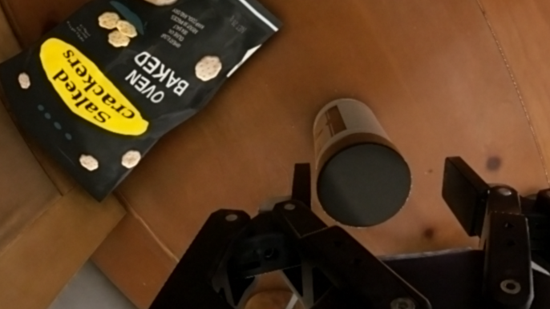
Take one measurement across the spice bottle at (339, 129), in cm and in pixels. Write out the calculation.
Real size ≈ 3.7 cm
Opposite edges: (314, 138), (375, 117)
Size in pixels = √((375 - 314)² + (138 - 117)²) = 65 px
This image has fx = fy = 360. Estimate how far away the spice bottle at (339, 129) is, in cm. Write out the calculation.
Distance = focal length × real size / size in pixels = 360 × 3.7 / 65 = 20.5 cm
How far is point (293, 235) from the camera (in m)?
0.100
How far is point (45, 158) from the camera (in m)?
0.202
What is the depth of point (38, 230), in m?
0.170
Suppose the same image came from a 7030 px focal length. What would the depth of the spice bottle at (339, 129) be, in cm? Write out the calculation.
Distance = focal length × real size / size in pixels = 7030 × 3.7 / 65 = 400.2 cm
